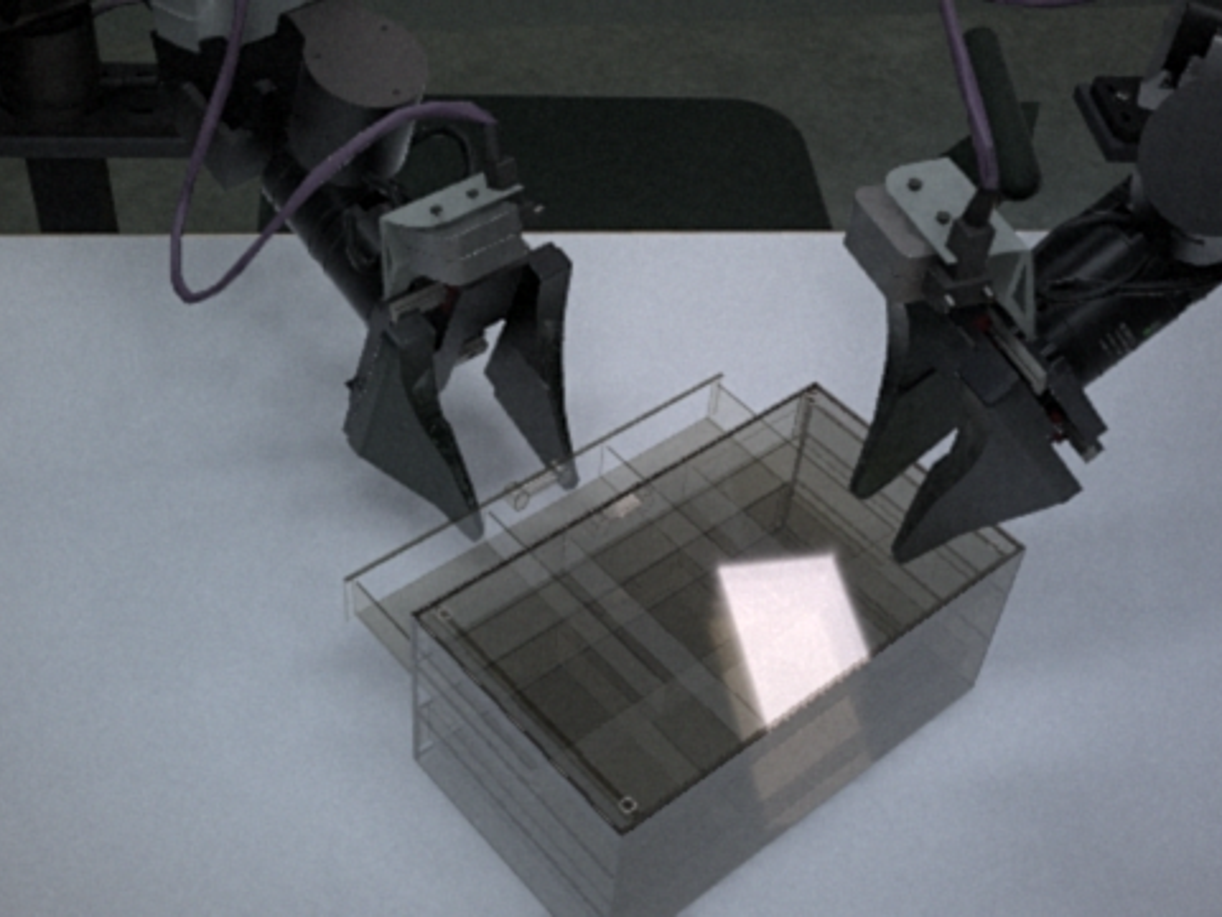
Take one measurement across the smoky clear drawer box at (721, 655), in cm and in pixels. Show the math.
Actual size ≈ 20.5 cm
Opposite edges: (569, 456), (830, 797)
Apparent size = sqrt((830 - 569)^2 + (797 - 456)^2) = 429 px
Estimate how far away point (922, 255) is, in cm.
58.4
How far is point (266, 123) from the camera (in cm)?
80.6
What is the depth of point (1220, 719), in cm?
80.3
